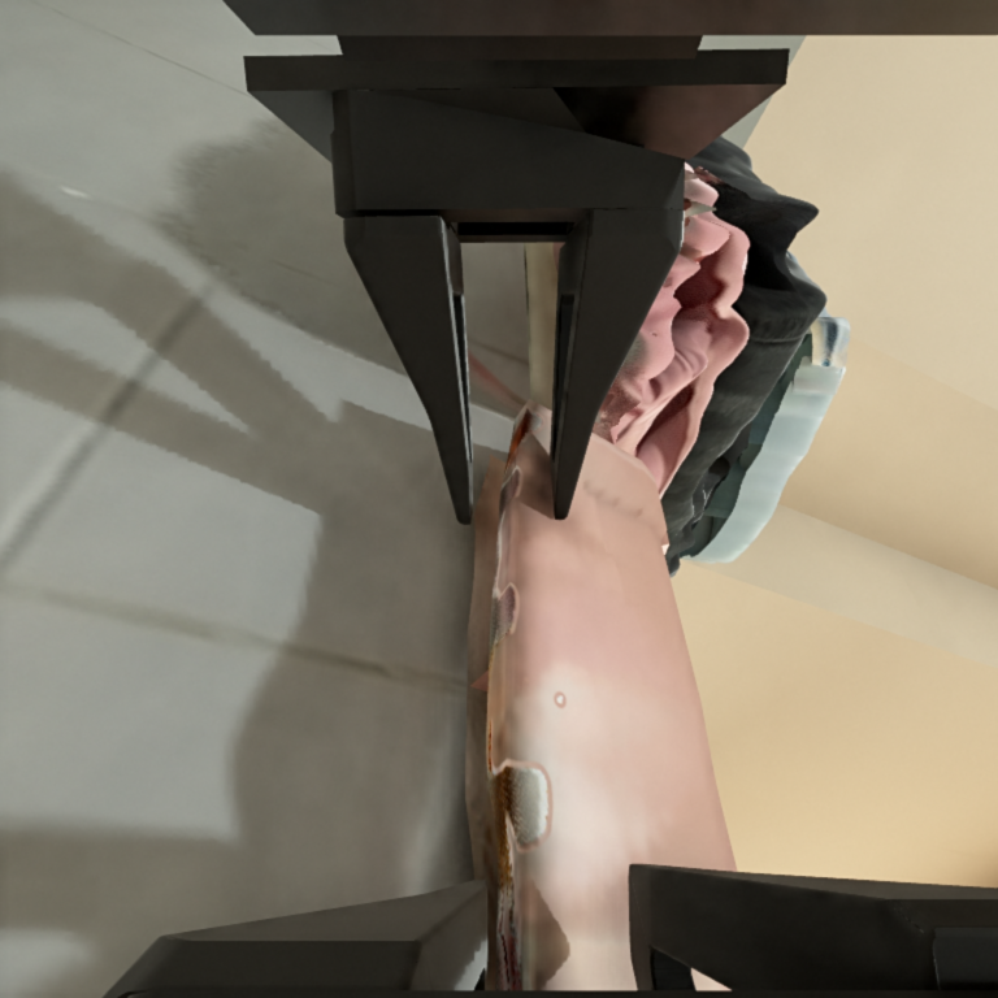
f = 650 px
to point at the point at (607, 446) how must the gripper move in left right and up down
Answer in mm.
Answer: Translate 26 mm to the right and 98 mm up.
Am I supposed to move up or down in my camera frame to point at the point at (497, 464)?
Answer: Go up to aim at the point at (497, 464).
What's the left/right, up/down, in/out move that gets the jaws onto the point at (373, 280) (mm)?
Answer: Shift 35 mm to the left, 116 mm up and 13 mm forward.
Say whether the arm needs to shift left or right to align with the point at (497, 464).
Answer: Looks like left.
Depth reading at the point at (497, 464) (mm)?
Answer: Somewhere near 211 mm.
